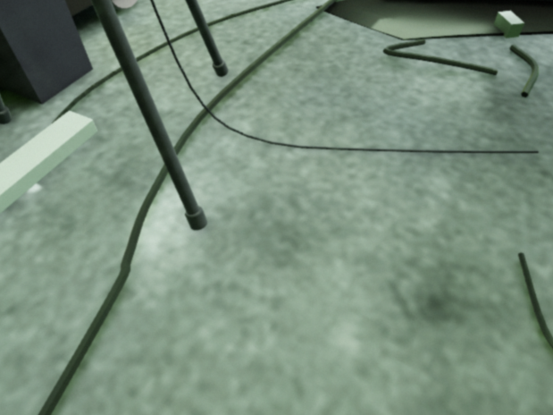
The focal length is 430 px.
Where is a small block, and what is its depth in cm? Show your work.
Location: (515, 27)
Edge pixels: (497, 15), (519, 34)
Size in pixels = sqrt((519 - 497)^2 + (34 - 15)^2) = 29 px
Real size ≈ 7.0 cm
Depth = focal length * real size / size in pixels = 430 * 7.0 / 29 = 103.8 cm
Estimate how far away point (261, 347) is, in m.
0.536
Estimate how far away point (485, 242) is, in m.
0.634
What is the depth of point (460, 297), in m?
0.577
